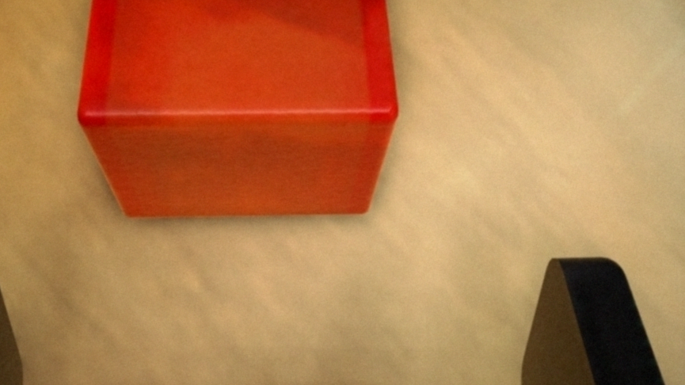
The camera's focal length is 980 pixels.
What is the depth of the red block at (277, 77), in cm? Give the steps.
True span ≈ 3.8 cm
Edge pixels: (81, 80), (395, 76)
Apparent span = √((395 - 81)² + (80 - 76)²) = 314 px
Distance from the camera = focal length × true span / apparent span = 980 × 3.8 / 314 = 11.9 cm
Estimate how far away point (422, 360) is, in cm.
15.3
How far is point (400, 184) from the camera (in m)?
0.154
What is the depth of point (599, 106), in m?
0.154
